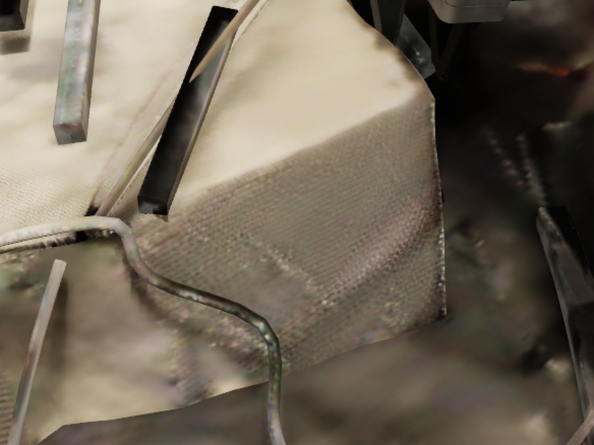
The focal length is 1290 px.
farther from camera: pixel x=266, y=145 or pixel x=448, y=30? pixel x=448, y=30
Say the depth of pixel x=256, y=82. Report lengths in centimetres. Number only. 70.0
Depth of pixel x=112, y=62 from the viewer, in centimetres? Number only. 72.9
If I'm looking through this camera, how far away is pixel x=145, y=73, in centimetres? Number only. 71.8
